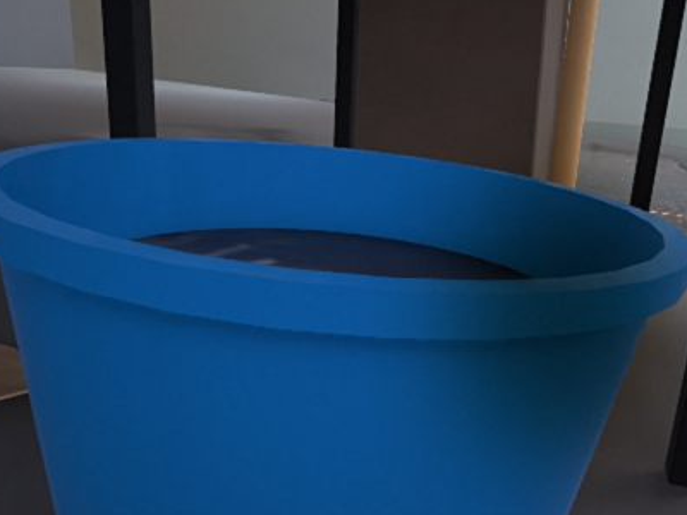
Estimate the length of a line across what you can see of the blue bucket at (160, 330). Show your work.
Real size ≈ 22.2 cm
Opposite edges: (24, 375), (624, 375)
Size in pixels = 624 - 24 = 600 px
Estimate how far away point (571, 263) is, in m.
0.408
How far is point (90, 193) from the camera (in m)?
0.384
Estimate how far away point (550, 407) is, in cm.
24.7
